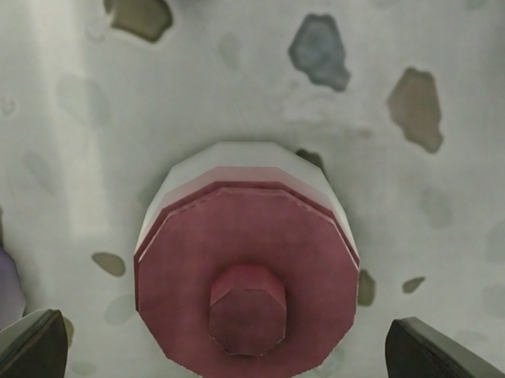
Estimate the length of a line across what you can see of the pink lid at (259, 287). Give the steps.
True size ≈ 4.6 cm
Edge pixels: (138, 282), (357, 291)
Size in the image = √((357 - 138)² + (291 - 282)²) = 219 px
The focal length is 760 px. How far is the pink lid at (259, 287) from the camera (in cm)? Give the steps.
Depth = focal length · true size / size in the image = 760 · 4.6 / 219 = 16.0 cm
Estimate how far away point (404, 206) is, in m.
0.18
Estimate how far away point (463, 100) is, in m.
0.17
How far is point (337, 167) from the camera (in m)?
0.18
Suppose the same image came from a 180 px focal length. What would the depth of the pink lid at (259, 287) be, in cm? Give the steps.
Depth = focal length · true size / size in the image = 180 · 4.6 / 219 = 3.8 cm
